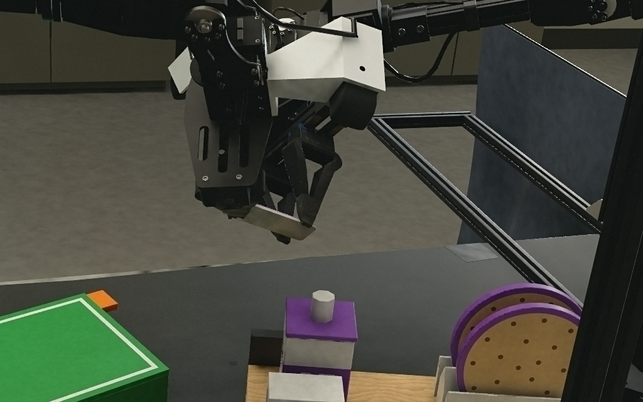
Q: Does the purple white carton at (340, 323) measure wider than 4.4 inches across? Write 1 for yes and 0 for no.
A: 0
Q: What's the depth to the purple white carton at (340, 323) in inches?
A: 30.9 inches.
